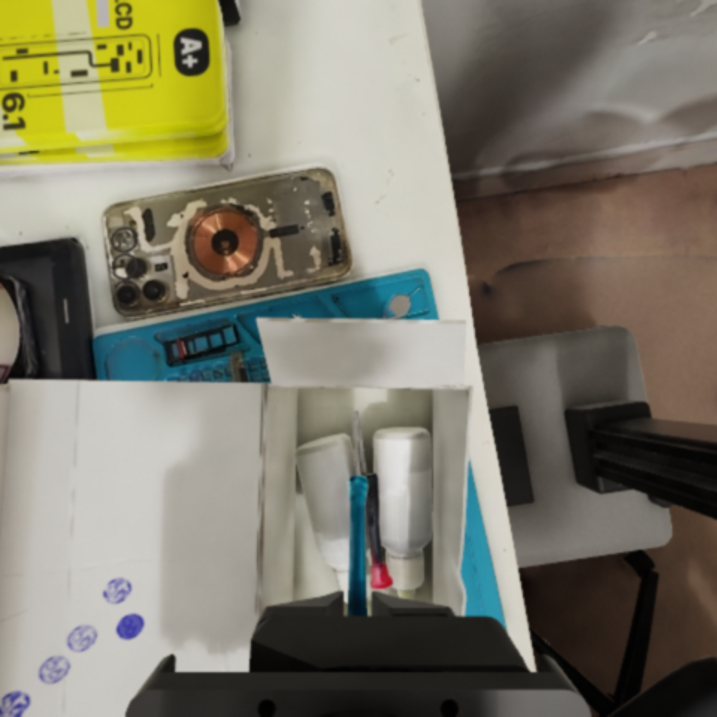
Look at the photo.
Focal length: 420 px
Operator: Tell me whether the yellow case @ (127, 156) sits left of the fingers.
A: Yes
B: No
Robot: A: Yes
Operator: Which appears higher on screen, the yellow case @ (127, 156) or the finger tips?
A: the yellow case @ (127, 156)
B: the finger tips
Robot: A: the yellow case @ (127, 156)
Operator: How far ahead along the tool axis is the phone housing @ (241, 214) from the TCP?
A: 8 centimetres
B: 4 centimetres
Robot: A: 8 centimetres
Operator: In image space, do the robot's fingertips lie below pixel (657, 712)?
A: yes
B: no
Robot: B: no
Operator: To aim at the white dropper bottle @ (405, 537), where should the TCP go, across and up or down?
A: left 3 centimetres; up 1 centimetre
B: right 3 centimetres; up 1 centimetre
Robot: B: right 3 centimetres; up 1 centimetre
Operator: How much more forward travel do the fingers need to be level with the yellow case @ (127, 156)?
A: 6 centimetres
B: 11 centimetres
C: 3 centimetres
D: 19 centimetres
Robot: A: 6 centimetres
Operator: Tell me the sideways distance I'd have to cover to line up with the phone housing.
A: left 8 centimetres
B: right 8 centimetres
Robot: A: left 8 centimetres
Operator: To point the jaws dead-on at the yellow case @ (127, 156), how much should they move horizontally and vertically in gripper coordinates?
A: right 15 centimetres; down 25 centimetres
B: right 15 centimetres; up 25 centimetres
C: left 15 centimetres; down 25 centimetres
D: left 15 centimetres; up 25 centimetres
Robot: D: left 15 centimetres; up 25 centimetres
